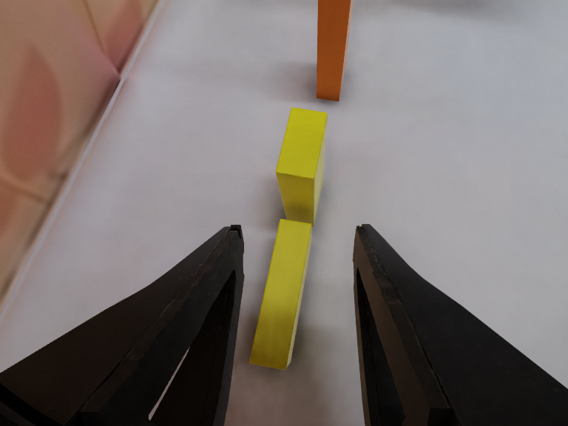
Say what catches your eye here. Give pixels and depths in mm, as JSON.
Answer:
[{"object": "orange block", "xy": [333, 58], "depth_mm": 166}, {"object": "short yellow block", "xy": [295, 188], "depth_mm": 127}]

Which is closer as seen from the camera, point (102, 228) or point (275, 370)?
point (275, 370)

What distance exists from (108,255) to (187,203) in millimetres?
47

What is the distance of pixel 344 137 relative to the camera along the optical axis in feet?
0.617

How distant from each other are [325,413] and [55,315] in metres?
0.136

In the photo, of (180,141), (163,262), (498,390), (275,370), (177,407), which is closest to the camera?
(498,390)

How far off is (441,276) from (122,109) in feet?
0.678

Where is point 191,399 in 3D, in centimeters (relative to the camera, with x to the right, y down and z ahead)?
(-2.3, 4.6, 8.3)

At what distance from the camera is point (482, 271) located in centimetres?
15.5

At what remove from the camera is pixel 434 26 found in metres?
0.211

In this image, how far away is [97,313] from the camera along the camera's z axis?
0.166m

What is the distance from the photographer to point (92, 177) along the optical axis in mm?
192

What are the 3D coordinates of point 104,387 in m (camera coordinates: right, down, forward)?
(-0.023, 0.023, 0.045)

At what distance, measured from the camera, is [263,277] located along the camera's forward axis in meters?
0.165

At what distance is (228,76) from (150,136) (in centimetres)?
6.1

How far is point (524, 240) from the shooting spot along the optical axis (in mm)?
158

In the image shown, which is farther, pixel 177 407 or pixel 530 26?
pixel 530 26

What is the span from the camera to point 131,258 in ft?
0.572
